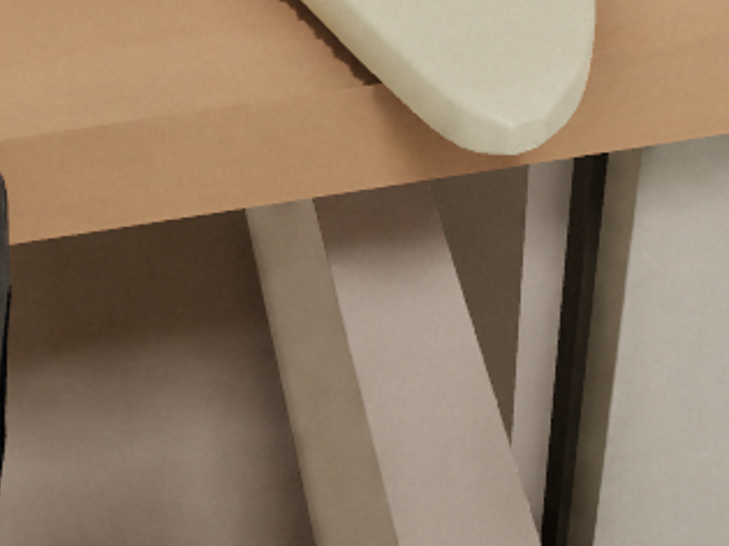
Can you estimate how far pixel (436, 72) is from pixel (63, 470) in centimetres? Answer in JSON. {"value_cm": 24.9}
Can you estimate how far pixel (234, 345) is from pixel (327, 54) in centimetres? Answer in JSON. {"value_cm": 23.9}
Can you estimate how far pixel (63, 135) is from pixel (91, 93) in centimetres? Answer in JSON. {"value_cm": 0.6}
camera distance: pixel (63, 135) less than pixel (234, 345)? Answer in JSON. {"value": true}
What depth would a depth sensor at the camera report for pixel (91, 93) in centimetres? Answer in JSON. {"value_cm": 19.8}
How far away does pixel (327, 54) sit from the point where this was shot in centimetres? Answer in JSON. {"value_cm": 20.1}
